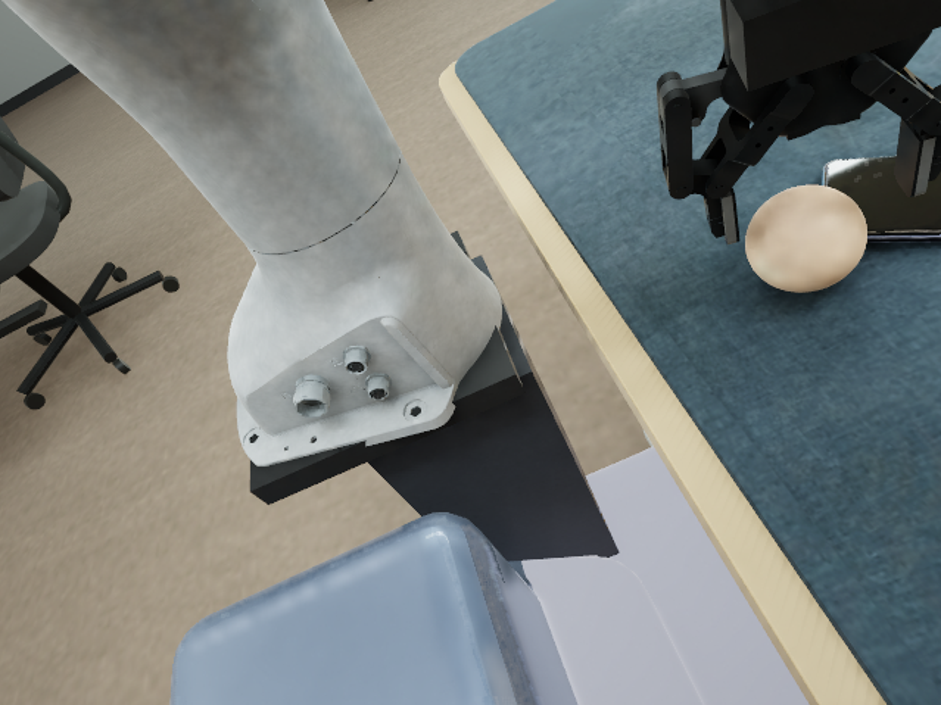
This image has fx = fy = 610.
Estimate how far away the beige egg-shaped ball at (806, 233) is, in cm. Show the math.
Real span ≈ 6.0 cm
Edges: (806, 185), (806, 291)
Apparent span = 291 - 185 = 106 px
Distance from the camera = focal length * real span / apparent span = 610 * 6.0 / 106 = 34.5 cm
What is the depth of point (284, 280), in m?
0.358
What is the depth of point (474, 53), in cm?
75.6
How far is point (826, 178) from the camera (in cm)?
41.3
